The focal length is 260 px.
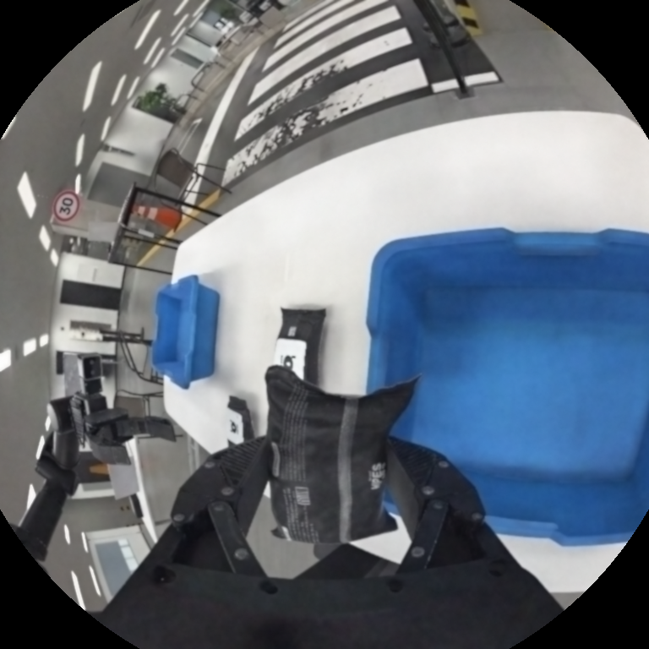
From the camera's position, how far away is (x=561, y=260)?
0.138 meters

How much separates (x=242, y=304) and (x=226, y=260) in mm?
138

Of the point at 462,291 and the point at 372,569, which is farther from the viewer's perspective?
the point at 372,569

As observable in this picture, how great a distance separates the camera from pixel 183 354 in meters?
0.647

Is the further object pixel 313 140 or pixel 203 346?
pixel 313 140

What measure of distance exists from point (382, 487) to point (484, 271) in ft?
0.622

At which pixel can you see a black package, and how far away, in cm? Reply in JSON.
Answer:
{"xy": [313, 506], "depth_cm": 12.0}

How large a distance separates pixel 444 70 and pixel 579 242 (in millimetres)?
1795

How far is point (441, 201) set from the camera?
25.4 cm

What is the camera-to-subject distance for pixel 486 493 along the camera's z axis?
0.548 ft

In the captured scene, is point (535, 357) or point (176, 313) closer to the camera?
point (535, 357)

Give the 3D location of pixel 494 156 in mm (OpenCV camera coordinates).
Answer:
(199, -196, 209)

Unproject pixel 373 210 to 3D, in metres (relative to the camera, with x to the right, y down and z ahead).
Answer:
(0.065, -0.149, 0.311)

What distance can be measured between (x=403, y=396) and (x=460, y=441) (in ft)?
0.502

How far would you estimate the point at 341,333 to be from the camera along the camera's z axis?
32.6 cm

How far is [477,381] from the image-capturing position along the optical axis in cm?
21.6

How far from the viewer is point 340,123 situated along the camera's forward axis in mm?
1381

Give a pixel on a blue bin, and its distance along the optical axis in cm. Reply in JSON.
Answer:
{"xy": [174, 332], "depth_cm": 68.5}

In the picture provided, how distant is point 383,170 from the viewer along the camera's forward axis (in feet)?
1.002
